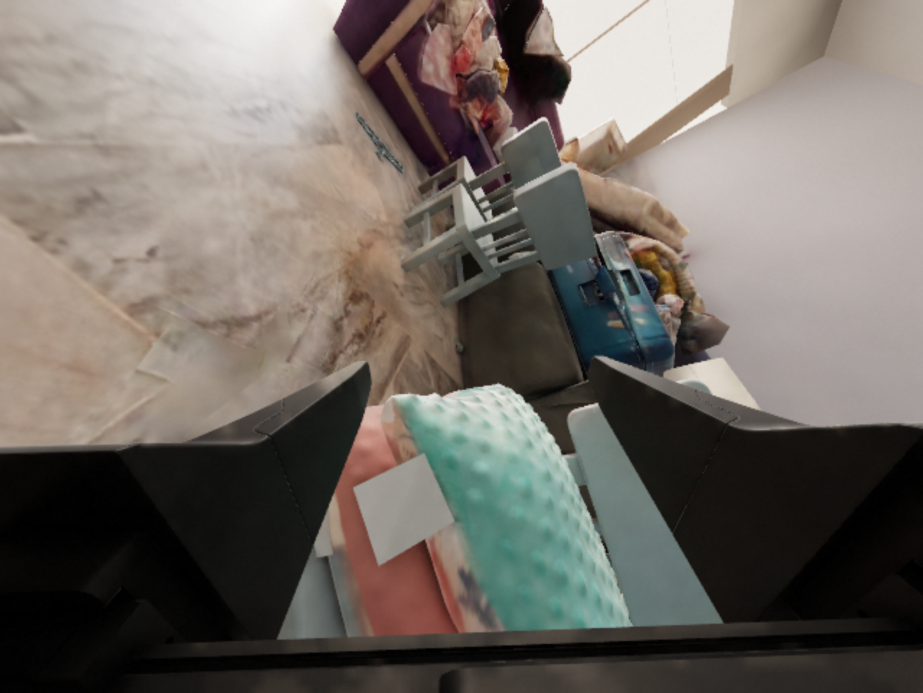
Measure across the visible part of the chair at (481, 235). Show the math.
Physical size: about 66.1 cm
Opposite edges: (400, 263), (586, 200)
Apparent size = sqrt((586 - 400)^2 + (263 - 200)^2) = 196 px
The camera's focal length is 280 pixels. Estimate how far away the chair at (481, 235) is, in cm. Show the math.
Distance from the camera = focal length * physical size / apparent size = 280 * 66.1 / 196 = 94.4 cm
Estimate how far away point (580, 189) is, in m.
0.822
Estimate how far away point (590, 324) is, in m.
1.039
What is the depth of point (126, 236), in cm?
41.2
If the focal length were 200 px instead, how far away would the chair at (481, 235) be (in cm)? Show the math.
Distance from the camera = focal length * physical size / apparent size = 200 * 66.1 / 196 = 67.4 cm
